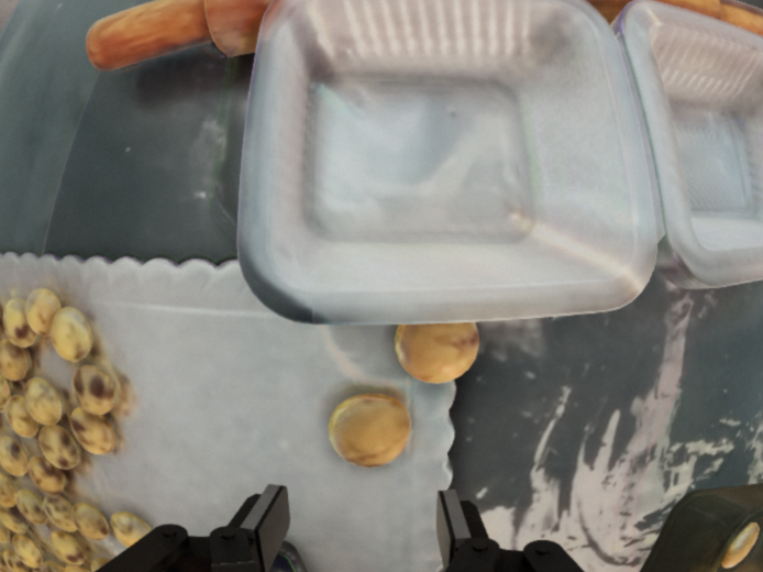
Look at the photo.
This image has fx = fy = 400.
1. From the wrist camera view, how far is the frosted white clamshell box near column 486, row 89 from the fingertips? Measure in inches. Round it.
Approx. 8 in.
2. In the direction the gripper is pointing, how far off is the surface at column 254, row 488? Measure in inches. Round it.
Approx. 2 in.
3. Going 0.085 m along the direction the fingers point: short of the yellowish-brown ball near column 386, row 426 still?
No.
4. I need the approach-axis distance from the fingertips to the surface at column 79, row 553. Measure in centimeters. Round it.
Approx. 4 cm.
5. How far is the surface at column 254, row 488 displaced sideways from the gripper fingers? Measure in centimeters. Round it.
Left: 6 cm.
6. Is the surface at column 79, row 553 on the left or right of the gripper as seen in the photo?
Left.
